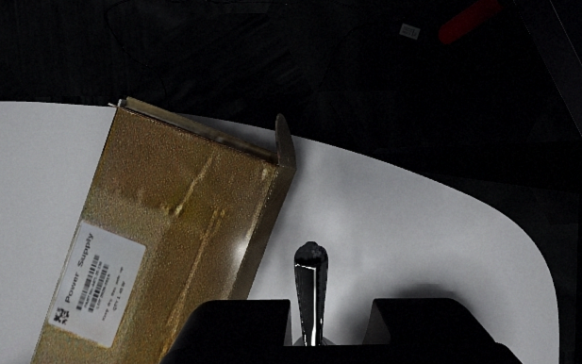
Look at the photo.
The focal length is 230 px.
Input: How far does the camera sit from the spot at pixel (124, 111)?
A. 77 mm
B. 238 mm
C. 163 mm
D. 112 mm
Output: C
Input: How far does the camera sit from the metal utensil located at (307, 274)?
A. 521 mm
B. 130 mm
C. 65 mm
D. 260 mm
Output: B
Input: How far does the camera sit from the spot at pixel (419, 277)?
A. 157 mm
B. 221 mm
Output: B
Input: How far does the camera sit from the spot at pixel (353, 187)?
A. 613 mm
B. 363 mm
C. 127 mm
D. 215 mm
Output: D
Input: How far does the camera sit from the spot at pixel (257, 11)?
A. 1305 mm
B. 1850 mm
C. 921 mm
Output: C
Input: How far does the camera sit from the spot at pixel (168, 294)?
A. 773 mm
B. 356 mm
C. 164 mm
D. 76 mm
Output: C
